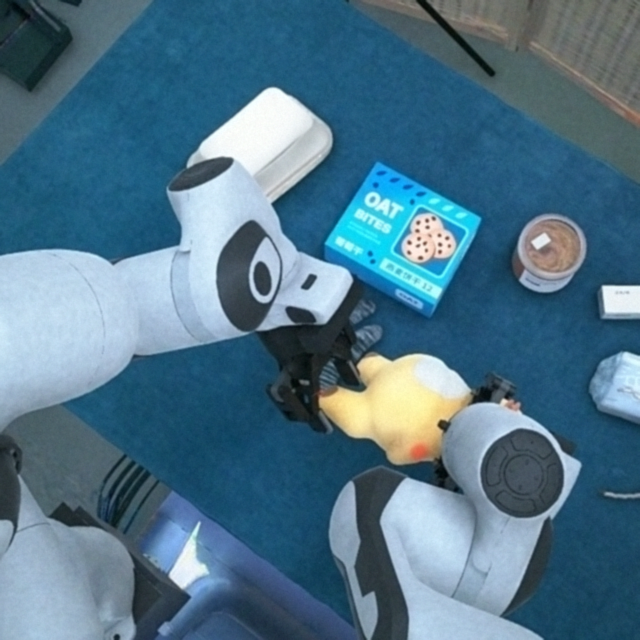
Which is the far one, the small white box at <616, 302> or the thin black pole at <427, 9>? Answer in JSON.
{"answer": "thin black pole"}

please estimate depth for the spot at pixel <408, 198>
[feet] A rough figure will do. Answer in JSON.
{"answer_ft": 5}

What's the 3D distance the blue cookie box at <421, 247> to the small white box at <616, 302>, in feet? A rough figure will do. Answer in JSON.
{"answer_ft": 1}

